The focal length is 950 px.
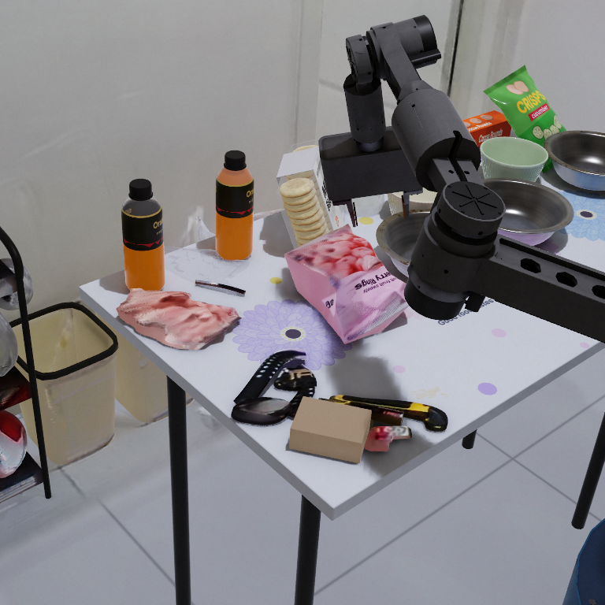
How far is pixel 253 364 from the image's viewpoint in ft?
4.10

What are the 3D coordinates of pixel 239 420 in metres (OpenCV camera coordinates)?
(-0.076, 0.142, 1.151)

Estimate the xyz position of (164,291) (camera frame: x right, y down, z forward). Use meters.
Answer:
(-0.200, -0.017, 1.379)

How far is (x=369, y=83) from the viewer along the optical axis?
3.845ft

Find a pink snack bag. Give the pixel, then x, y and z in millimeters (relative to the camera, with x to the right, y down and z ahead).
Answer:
(330, 276), at (39, -36, 1318)

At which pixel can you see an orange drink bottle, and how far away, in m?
(139, 244), 1.313 m

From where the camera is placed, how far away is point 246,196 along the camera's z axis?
139.3 centimetres

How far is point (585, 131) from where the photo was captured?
1789mm

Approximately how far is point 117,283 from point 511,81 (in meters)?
0.86

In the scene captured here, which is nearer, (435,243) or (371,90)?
(435,243)

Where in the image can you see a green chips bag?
(533, 113)

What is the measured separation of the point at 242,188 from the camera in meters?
1.38

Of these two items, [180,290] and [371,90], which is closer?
[371,90]

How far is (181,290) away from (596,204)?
76.1 centimetres

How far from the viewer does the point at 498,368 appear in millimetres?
1268

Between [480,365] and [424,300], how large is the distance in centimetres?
30.6

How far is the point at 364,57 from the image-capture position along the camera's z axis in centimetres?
113.1

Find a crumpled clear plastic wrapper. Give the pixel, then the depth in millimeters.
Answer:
(206, 269), 1404 millimeters

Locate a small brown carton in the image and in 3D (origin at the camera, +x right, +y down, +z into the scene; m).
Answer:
[314, 428], at (0.014, 0.146, 1.106)

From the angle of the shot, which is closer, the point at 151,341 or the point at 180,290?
the point at 151,341

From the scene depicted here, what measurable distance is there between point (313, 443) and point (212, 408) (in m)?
0.15

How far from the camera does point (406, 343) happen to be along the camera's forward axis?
51.35 inches
